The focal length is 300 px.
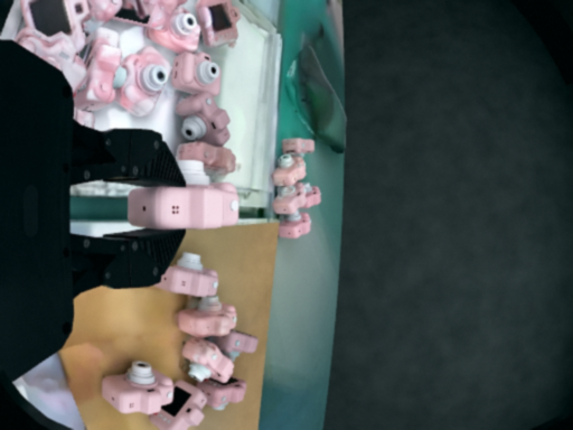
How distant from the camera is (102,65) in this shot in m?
0.217

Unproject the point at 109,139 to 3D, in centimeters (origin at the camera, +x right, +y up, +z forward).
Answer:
(-7.6, 3.2, 10.8)

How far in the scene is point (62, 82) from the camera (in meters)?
0.061

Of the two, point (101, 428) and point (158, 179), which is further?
point (101, 428)

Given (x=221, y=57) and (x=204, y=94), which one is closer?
(x=204, y=94)

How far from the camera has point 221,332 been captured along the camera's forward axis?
1.201 feet

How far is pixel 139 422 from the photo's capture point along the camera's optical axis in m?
0.299

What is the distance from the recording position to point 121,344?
0.962 ft

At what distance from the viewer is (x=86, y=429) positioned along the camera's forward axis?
9.02 inches

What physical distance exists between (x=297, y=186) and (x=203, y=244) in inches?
11.37

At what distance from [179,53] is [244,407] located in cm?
64.8

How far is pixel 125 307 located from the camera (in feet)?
0.995

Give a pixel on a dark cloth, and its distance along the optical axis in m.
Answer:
(319, 120), 0.743 m

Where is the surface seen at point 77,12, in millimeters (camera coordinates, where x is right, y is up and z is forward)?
(-189, 183, 178)

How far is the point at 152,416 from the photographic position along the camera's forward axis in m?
0.308

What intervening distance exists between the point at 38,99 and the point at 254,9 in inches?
22.62

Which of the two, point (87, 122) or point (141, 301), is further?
point (141, 301)

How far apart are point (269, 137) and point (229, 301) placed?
31.6cm
